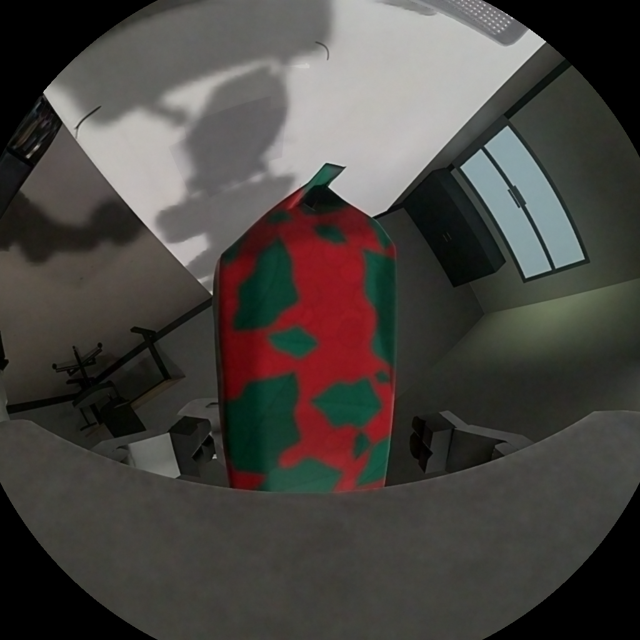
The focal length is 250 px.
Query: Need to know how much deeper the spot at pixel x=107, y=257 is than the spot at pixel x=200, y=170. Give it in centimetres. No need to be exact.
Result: 83
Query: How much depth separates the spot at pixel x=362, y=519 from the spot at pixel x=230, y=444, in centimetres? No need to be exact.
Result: 5
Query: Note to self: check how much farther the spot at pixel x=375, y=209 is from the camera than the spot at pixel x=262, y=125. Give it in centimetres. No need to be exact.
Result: 62
